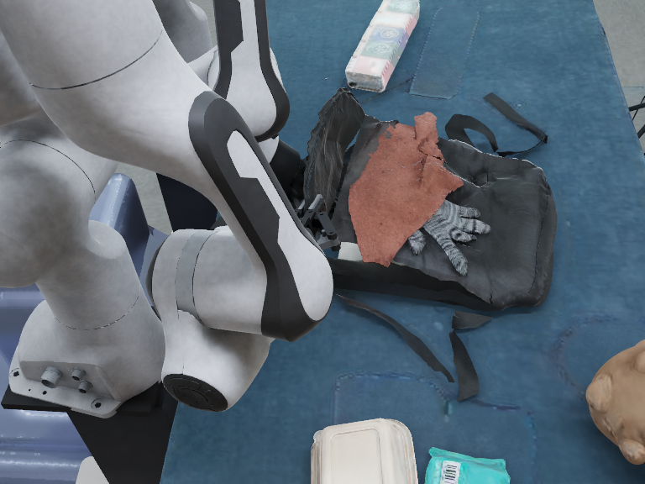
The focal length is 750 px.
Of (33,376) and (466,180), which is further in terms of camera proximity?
(466,180)

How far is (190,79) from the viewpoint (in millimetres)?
584

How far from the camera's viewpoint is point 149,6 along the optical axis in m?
0.549

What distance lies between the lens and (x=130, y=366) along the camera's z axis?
0.965 meters

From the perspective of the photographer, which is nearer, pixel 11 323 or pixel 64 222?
pixel 64 222

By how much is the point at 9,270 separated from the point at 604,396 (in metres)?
0.664

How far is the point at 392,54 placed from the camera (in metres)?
1.441

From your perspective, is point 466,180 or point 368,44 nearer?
point 466,180

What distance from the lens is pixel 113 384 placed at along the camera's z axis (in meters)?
0.960

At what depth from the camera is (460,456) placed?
90.7cm

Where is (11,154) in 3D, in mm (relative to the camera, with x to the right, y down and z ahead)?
(-307, -87, 744)

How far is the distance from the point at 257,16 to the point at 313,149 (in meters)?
0.193

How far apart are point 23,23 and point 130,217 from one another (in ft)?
2.492

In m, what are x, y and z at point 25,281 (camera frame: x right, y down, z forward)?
(-0.288, 0.038, 0.731)

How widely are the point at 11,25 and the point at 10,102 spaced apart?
174mm

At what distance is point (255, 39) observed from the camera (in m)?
0.886

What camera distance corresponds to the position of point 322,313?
2.295 ft

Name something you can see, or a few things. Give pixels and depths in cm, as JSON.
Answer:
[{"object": "black bag", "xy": [493, 183], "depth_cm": 116.5}, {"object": "pastel tissue pack", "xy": [364, 61], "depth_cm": 142.3}, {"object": "reddish brown cloth", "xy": [408, 195], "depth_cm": 107.3}, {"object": "grey striped glove", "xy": [454, 225], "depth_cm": 107.7}]
